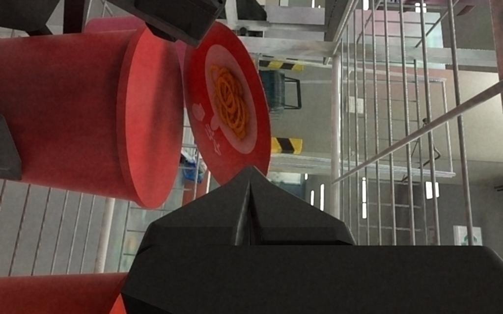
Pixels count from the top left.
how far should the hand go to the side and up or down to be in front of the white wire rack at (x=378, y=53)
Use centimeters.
Shift 16 cm right and 0 cm up.
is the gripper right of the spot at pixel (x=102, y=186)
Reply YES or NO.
YES
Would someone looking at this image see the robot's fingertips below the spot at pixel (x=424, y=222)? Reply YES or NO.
NO.
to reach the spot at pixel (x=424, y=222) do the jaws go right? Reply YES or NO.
YES
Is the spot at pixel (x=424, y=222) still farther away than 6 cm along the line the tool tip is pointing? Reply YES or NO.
YES
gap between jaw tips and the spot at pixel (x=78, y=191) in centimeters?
The spot at pixel (x=78, y=191) is 10 cm away.
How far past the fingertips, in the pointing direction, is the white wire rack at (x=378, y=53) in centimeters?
That'd be 28 cm.
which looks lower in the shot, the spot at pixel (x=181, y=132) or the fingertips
The fingertips are lower in the shot.
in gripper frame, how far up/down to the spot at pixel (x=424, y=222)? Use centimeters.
Move the gripper 16 cm down.
